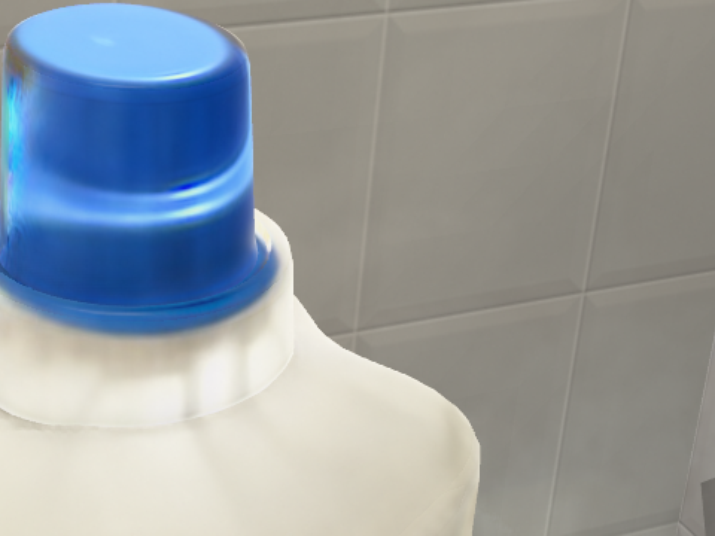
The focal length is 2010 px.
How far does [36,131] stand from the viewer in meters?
0.310

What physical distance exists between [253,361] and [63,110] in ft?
0.178

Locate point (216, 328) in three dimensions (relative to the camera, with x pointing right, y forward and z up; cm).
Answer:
(-2.3, 32.2, -1.0)

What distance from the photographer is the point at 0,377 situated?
1.055 ft

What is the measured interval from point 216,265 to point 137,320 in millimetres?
18

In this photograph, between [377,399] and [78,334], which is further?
[377,399]

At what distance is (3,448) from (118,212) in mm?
43

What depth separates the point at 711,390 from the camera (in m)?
1.710

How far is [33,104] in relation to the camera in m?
0.308

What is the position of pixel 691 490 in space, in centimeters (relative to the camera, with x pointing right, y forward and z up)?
(29.1, 175.6, -19.4)

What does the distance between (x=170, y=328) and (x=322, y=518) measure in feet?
0.127

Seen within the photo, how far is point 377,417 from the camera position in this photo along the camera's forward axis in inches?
13.49

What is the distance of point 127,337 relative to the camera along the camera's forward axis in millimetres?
315

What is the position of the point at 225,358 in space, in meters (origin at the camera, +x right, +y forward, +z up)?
(-0.021, 0.326, -0.015)

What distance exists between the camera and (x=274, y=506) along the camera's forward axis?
0.318 metres

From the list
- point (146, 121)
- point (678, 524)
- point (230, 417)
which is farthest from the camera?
point (678, 524)

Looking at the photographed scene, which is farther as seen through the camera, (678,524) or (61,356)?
(678,524)

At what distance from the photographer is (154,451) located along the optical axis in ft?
1.046

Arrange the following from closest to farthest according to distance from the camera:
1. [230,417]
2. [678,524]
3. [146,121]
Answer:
[146,121] < [230,417] < [678,524]

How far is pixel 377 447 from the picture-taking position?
0.337m

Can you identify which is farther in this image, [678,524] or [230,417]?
[678,524]

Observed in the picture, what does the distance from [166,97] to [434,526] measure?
85mm

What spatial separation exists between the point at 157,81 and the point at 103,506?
6.7 cm
